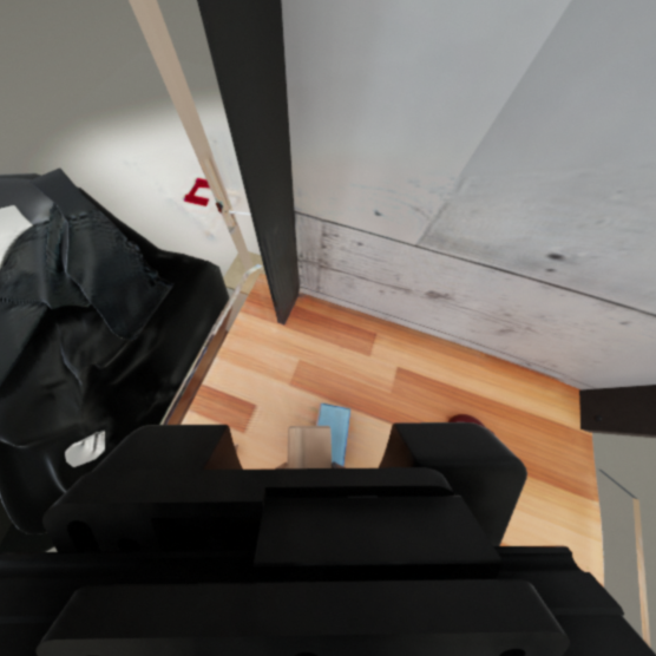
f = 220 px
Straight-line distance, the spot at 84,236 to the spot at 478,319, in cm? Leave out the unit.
47
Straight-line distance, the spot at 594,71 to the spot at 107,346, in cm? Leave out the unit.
38
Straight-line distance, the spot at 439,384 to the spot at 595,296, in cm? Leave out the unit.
14
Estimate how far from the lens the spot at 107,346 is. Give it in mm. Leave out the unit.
234
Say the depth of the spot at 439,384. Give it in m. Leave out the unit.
0.25
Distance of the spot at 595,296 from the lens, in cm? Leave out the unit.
16
